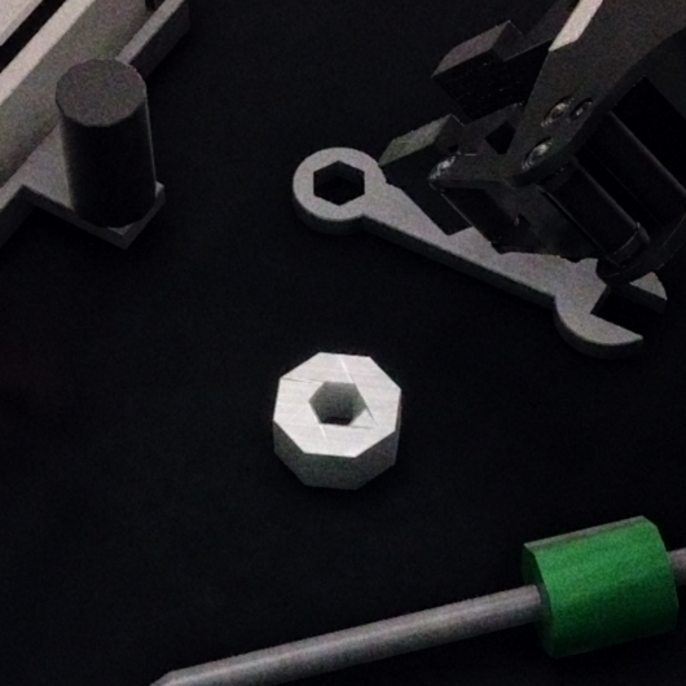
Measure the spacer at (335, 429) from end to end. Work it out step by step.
True span: about 2.4 cm
Opposite edges: (330, 487), (342, 354)
Apparent span = sqrt((342 - 330)^2 + (487 - 354)^2) = 134 px
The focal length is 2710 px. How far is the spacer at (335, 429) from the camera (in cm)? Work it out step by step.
Depth = focal length * true span / apparent span = 2710 * 2.4 / 134 = 48.5 cm
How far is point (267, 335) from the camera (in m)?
0.508
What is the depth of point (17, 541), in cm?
48.2
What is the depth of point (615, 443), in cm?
49.5
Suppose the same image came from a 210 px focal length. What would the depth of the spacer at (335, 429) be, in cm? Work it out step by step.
Depth = focal length * true span / apparent span = 210 * 2.4 / 134 = 3.8 cm
